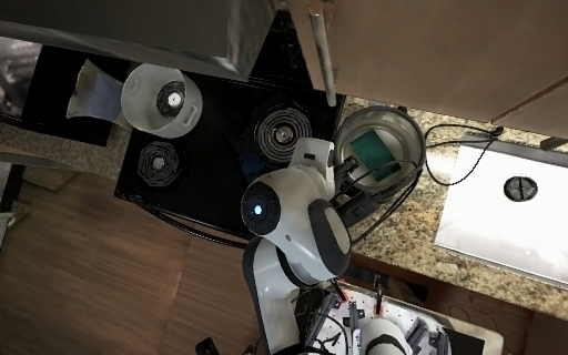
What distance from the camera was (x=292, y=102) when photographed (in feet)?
3.327

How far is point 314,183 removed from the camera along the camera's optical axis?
45.3 cm

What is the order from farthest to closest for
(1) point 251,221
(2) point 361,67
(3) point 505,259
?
(3) point 505,259 > (1) point 251,221 > (2) point 361,67

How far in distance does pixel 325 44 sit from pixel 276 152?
76.0 cm

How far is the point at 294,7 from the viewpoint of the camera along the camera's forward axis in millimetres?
266

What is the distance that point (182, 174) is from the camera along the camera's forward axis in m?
1.097

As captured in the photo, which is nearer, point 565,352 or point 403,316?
point 403,316

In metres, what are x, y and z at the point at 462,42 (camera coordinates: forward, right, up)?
(0.249, 0.152, 0.115)

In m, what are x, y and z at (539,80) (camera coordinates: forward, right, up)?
(0.271, 0.237, 0.090)

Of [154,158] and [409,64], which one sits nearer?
[409,64]

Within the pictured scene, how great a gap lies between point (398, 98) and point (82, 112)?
1.045 metres

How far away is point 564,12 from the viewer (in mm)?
190

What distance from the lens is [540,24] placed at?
0.205 m

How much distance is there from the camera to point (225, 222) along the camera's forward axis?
3.376 ft

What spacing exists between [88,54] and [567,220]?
5.782ft

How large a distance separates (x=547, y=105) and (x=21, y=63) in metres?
1.285

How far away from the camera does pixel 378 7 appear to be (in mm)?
234
